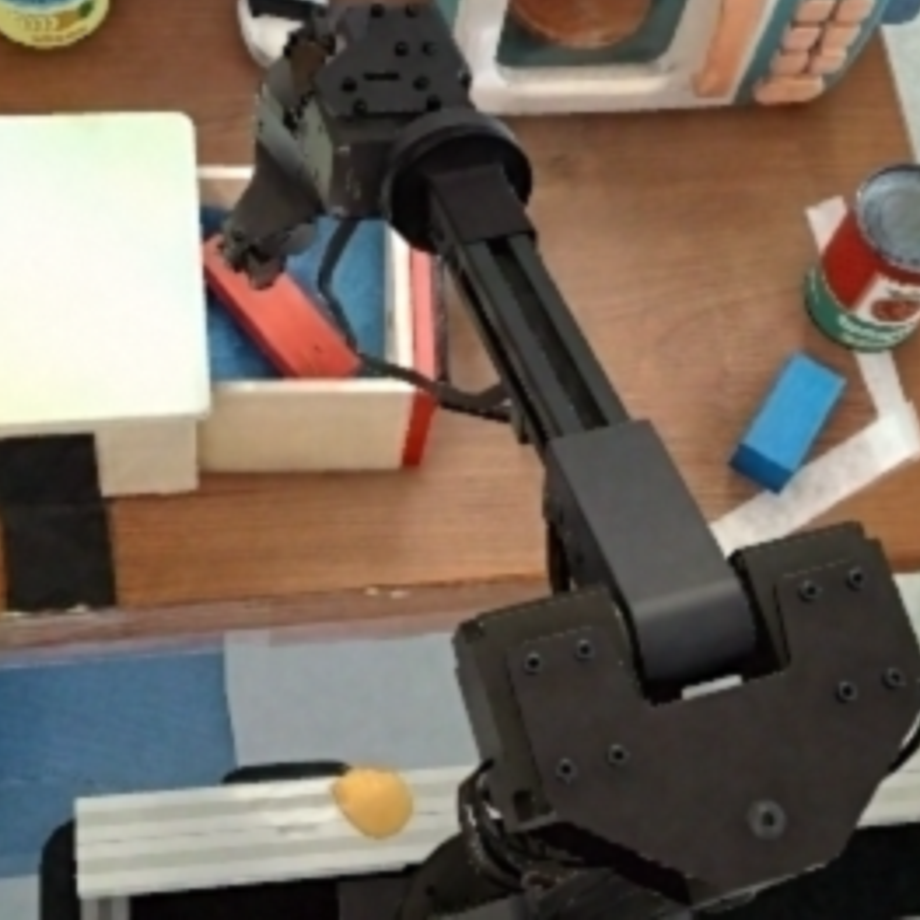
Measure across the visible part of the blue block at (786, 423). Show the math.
True span ≈ 6.6 cm
Opposite edges: (753, 482), (821, 364)
Span in the image = √((821 - 753)² + (482 - 364)²) = 136 px
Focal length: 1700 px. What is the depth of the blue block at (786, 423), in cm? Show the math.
Depth = focal length × true span / span in the image = 1700 × 6.6 / 136 = 82.5 cm
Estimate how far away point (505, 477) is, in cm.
80.4
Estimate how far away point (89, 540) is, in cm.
76.5
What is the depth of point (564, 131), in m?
0.891
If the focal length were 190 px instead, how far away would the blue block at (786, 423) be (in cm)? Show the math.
Depth = focal length × true span / span in the image = 190 × 6.6 / 136 = 9.2 cm
